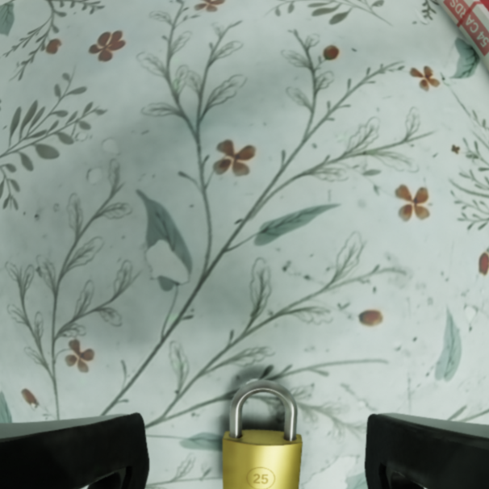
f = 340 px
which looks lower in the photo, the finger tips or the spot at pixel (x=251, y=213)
the finger tips
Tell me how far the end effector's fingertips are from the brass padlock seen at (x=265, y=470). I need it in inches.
1.4 inches
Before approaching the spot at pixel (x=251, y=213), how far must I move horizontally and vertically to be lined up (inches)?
left by 0.1 inches, then up by 2.1 inches
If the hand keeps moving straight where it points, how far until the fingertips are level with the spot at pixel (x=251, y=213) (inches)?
1.8 inches
